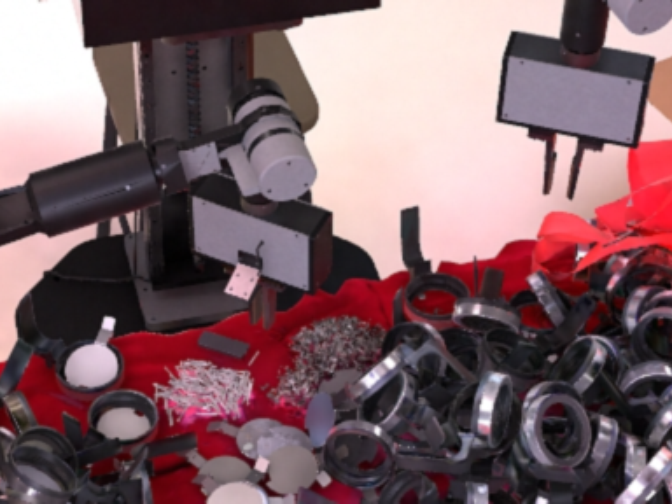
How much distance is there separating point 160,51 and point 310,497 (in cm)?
75.4

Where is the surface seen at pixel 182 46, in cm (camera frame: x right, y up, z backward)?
(-19.5, 26.1, -236.2)

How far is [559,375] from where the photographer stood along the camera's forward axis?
76.46 inches

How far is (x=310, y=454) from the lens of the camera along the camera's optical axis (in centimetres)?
188.7

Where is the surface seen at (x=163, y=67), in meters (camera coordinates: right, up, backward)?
(-0.221, 0.236, -2.377)

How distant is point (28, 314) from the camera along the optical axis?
1959mm

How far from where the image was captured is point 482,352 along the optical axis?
191.1 centimetres

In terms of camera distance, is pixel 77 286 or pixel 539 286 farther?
pixel 77 286

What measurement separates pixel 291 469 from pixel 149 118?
2.184ft

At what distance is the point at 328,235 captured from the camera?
73.35 inches

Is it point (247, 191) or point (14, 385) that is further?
point (14, 385)

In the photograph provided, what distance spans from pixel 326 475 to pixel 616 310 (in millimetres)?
388

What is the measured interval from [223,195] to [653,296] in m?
0.47

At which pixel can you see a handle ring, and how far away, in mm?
(62, 352), 1976 mm

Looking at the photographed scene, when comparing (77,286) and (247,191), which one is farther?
(77,286)

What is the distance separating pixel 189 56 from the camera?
7.666ft

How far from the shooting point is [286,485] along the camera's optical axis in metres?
1.87

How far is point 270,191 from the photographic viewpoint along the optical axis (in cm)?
170.1
